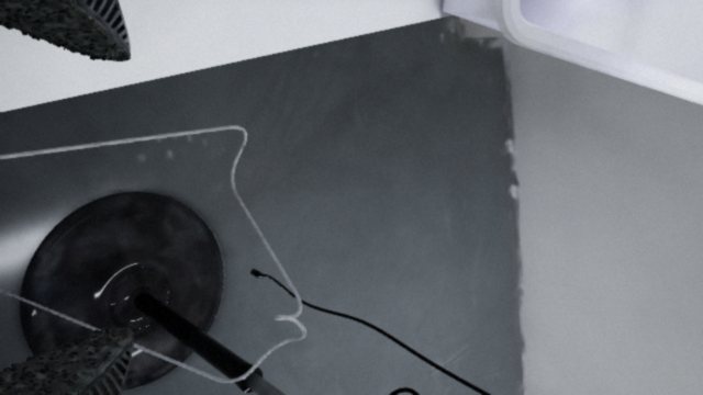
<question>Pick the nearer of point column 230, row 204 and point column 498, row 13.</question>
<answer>point column 498, row 13</answer>
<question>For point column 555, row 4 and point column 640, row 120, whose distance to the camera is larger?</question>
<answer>point column 640, row 120</answer>
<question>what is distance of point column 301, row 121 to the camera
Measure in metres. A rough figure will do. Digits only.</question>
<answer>1.5</answer>
